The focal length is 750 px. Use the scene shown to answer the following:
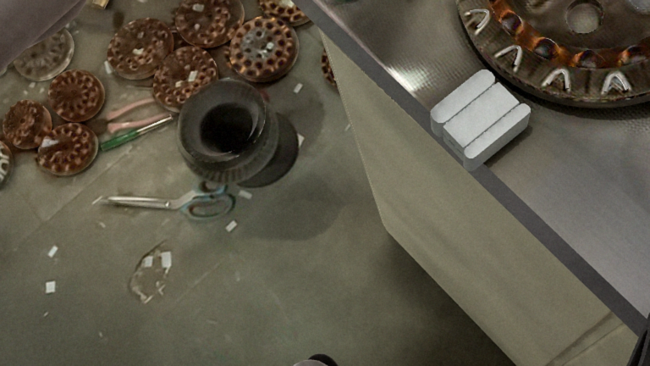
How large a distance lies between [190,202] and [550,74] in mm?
996

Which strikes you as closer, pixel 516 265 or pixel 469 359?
pixel 516 265

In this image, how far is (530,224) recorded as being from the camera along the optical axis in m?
0.43

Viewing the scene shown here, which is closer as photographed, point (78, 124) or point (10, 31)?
point (10, 31)

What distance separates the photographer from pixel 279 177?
1.32 metres

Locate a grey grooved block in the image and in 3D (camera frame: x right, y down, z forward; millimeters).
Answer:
[479,122], at (83, -32, 404)

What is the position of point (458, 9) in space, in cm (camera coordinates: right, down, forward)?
(7.7, -10.0, 43.4)

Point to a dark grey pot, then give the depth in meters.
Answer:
(203, 124), 1.365 meters

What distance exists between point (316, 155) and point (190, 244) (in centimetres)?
27.0

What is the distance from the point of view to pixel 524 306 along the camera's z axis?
2.371ft

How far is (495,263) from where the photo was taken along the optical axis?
69.1 centimetres

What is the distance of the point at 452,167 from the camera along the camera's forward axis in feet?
1.87

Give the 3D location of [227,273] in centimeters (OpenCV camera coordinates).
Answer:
(-16.6, 15.3, 128.1)

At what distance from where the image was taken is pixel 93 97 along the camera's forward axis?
1393 mm

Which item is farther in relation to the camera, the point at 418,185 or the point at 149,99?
the point at 149,99

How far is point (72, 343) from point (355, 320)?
19.21 inches

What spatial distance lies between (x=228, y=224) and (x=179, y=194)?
109 millimetres

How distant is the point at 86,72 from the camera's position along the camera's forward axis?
1416 millimetres

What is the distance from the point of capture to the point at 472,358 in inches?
46.13
